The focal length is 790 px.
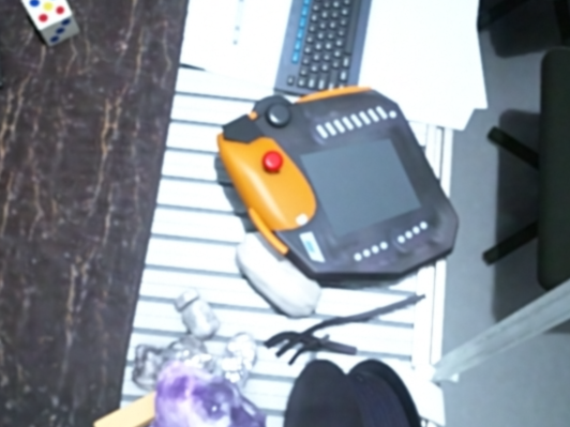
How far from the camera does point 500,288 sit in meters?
1.88

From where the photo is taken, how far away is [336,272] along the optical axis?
1035 millimetres

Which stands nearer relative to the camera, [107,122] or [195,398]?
[195,398]

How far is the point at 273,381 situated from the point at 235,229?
21.8cm

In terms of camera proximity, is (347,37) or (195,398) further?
(347,37)

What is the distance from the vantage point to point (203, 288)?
1106 millimetres

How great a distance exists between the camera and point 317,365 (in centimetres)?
95.1

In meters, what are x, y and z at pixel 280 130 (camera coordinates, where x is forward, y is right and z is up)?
(1.065, -0.006, 0.113)

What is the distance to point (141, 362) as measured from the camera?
106.1 cm

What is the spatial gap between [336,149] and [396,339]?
0.28 metres

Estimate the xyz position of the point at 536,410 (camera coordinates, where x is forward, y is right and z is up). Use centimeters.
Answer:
(180.9, 57.6, -45.2)

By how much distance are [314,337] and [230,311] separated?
0.12 meters

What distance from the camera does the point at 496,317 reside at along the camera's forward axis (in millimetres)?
1864

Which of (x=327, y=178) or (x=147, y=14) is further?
(x=147, y=14)

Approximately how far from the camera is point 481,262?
6.228 ft

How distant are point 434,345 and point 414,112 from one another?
0.34 meters

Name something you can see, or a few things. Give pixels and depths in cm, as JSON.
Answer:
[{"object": "white paper", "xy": [428, 79], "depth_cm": 119.2}, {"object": "white cube", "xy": [53, 15], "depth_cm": 114.9}]

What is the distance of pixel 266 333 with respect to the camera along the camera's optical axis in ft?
3.58
